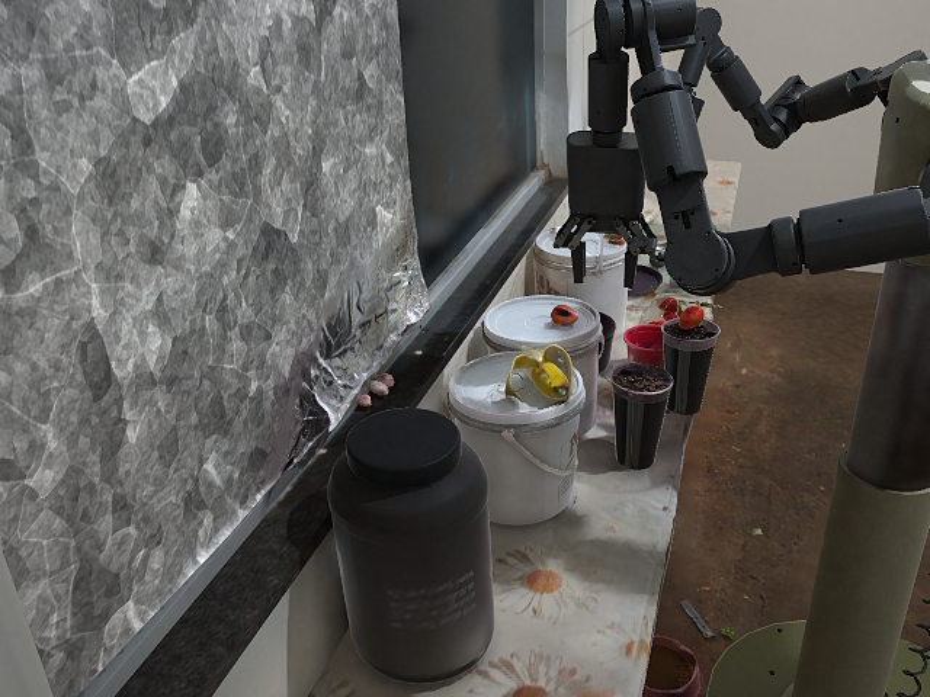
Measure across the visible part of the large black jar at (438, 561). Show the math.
Physical size ≈ 16.2 cm
Opposite edges: (340, 571), (491, 556)
Apparent size = √((491 − 340)² + (571 − 556)²) = 152 px
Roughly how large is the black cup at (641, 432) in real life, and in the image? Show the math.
Physical size ≈ 16.0 cm
Opposite edges: (641, 363), (641, 470)
Apparent size = 470 − 363 = 107 px
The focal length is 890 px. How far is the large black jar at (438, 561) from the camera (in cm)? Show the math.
Depth = focal length × physical size / apparent size = 890 × 16.2 / 152 = 94.9 cm
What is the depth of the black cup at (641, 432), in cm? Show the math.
Depth = focal length × physical size / apparent size = 890 × 16.0 / 107 = 133.1 cm
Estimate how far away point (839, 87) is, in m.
1.655
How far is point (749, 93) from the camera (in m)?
1.785
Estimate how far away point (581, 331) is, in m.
1.351
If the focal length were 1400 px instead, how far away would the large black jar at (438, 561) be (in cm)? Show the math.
Depth = focal length × physical size / apparent size = 1400 × 16.2 / 152 = 149.2 cm
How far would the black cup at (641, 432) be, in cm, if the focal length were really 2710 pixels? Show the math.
Depth = focal length × physical size / apparent size = 2710 × 16.0 / 107 = 405.2 cm
